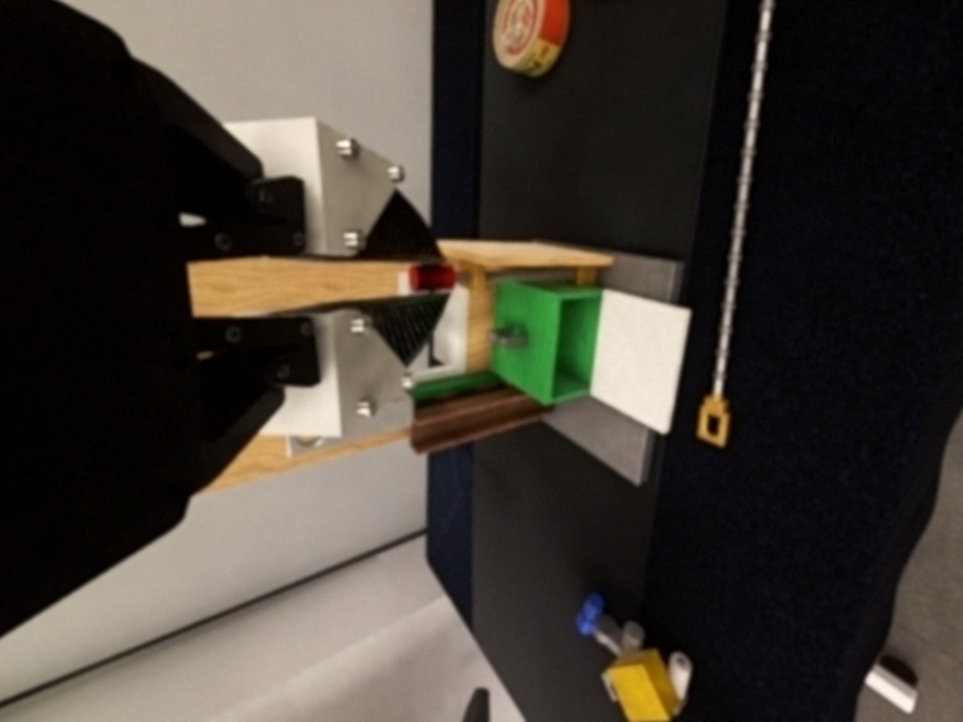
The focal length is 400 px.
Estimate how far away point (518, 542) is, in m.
0.506
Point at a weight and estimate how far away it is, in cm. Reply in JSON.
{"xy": [643, 693], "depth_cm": 31.3}
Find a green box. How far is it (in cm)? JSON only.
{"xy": [548, 362], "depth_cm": 31.3}
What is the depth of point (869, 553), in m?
0.223
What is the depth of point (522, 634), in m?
0.517
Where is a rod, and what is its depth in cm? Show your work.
Position in the image: (432, 283)
Opposite edges: (408, 278), (469, 278)
Size in the image = 469 − 408 = 61 px
Real size ≈ 4.0 cm
Depth = focal length × real size ÷ size in the image = 400 × 4.0 ÷ 61 = 26.2 cm
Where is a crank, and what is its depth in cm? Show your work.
Position in the image: (632, 642)
Opposite edges: (592, 630), (641, 644)
Size in the image = √((641 − 592)² + (644 − 630)²) = 51 px
Real size ≈ 4.7 cm
Depth = focal length × real size ÷ size in the image = 400 × 4.7 ÷ 51 = 36.9 cm
